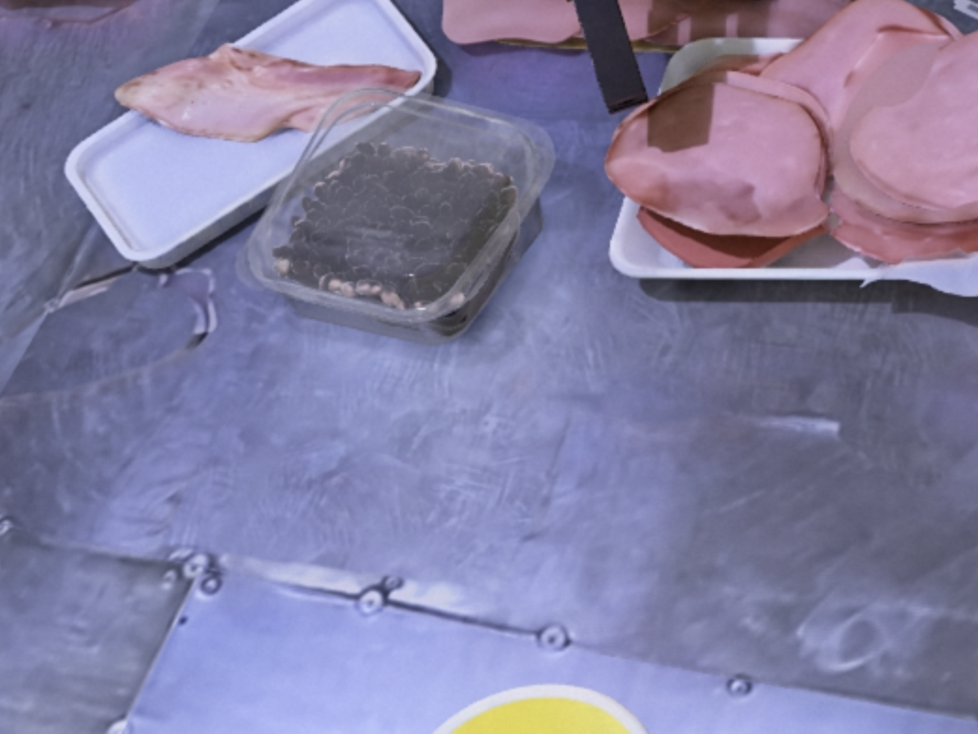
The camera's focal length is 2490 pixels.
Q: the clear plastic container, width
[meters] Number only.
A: 0.14
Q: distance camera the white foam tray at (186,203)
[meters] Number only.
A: 1.46
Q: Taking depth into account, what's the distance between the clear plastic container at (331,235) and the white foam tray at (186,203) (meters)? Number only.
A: 0.17
